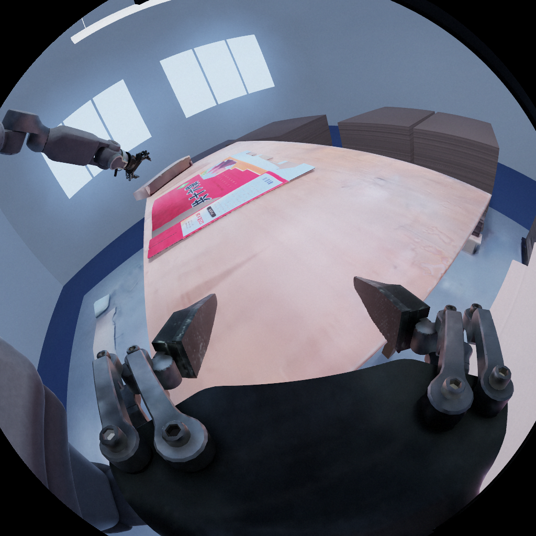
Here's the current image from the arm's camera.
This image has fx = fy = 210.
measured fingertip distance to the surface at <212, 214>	34.5 centimeters
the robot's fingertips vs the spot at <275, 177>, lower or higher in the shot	lower
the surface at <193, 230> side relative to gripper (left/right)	left
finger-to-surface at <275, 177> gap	38.9 centimeters
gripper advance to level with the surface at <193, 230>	28.9 centimeters
